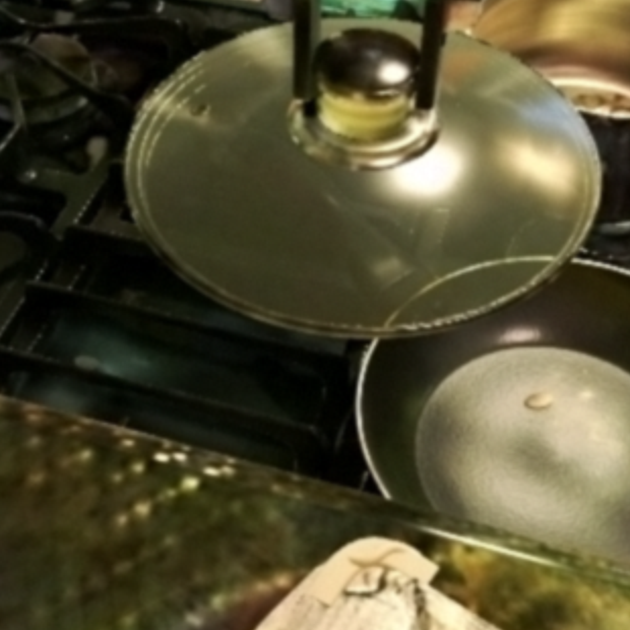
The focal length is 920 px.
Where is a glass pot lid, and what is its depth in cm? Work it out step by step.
Position in the image: (370, 220)
Endpoints: (124, 177), (601, 177)
Size in pixels = 601 - 124 = 477 px
True size ≈ 18.8 cm
Depth = focal length · true size / size in pixels = 920 · 18.8 / 477 = 36.3 cm
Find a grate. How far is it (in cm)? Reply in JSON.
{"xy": [11, 171], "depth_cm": 62.9}
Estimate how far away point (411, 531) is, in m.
0.32
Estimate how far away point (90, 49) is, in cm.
77.7
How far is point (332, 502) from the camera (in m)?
0.32
